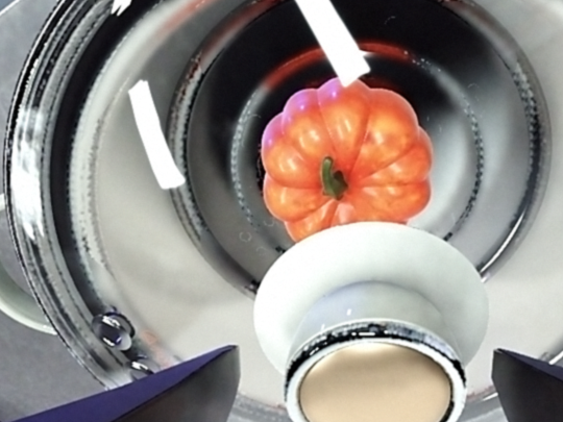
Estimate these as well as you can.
**Is pixel (39,404) less than 90 centimeters from the camera?**
yes

**How far back from the lens is pixel (287,287) in centimeters? Leave out the unit.**
12.4

**If I'm looking through this camera, how far away is pixel (415,289) in centimeters? Leave out the unit.**
11.7

**depth from camera for pixel (440,261)
[centimeters] Leave out the unit.**
11.3

**What's the depth of pixel (409,401) in this frame in centimeters? Leave out the unit.**
10.1

**Check which of pixel (89,412) and pixel (374,336) is farther from the camera.**
pixel (374,336)

**How far is pixel (374,336) away from pixel (409,401) in centimeters? Leave out the unit.**
2.1

